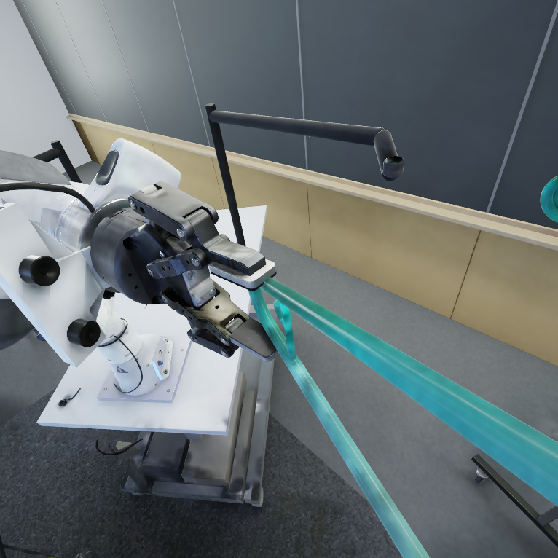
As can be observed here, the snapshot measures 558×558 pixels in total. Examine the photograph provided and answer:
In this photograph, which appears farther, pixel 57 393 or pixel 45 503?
pixel 45 503

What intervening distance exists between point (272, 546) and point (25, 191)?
1.501 meters

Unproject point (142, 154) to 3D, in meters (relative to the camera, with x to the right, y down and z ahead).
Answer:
(-0.119, -0.105, 0.293)

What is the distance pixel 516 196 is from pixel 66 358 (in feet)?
5.681

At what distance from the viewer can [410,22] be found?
4.819ft

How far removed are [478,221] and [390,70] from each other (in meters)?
0.762

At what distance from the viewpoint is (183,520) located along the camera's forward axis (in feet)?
4.364

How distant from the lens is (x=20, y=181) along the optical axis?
27.2 centimetres

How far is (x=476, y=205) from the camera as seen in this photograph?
1640 mm

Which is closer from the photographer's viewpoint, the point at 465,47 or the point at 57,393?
the point at 57,393

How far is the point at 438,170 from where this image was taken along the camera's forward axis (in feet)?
5.506

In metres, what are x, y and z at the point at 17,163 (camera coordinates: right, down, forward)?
(-0.221, -0.096, 0.276)

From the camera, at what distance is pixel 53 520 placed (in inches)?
53.69

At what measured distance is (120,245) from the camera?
245 millimetres

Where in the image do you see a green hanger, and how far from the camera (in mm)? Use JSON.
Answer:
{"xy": [457, 408], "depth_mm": 68}

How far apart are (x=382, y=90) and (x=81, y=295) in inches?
69.07

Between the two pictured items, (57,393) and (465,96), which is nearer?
(57,393)

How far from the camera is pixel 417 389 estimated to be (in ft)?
0.254
